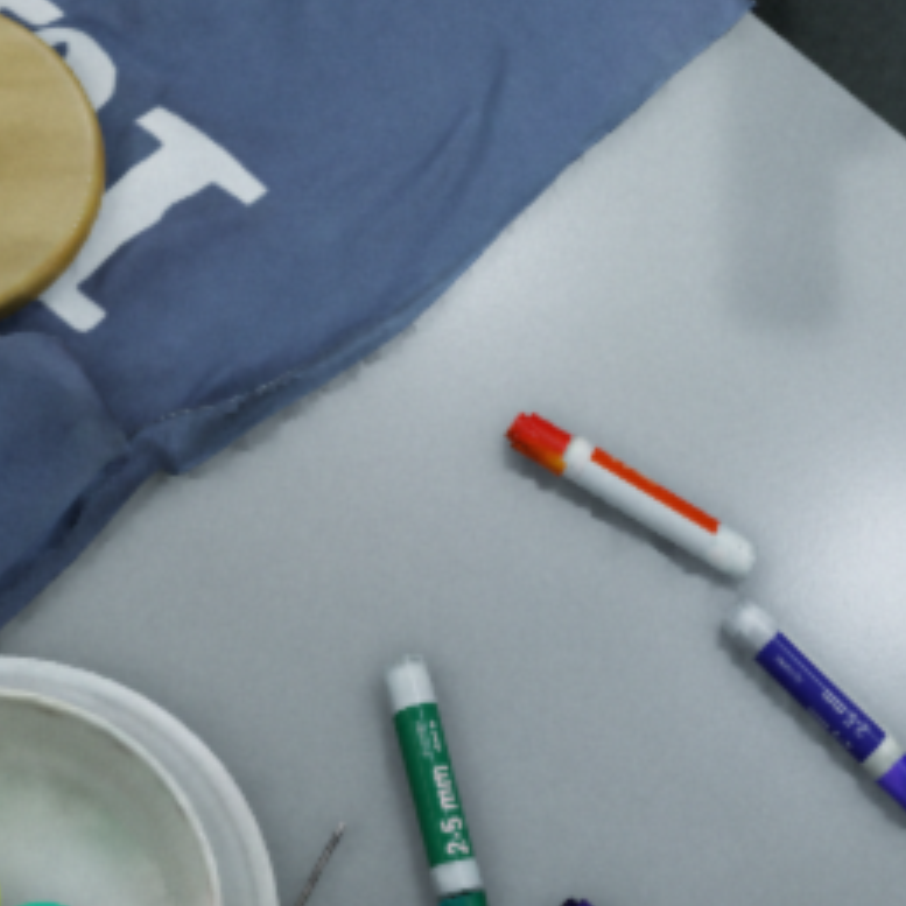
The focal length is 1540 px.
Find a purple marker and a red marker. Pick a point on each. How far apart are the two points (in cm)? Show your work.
Purple marker: at (785, 662), depth ≈ 65.3 cm
Red marker: at (725, 547), depth ≈ 66.4 cm
Offset in the image plane ≈ 5.4 cm
Depth offset = 66.4 - 65.3 = 1.1 cm
Total distance = √(offset in the image plane² + depth offset²) = √(5.4² + 1.1²) = 5.5 cm
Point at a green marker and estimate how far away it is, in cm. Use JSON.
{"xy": [449, 816], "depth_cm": 60.9}
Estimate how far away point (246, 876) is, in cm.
58.5
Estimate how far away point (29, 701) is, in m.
0.539
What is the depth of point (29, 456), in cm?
61.7
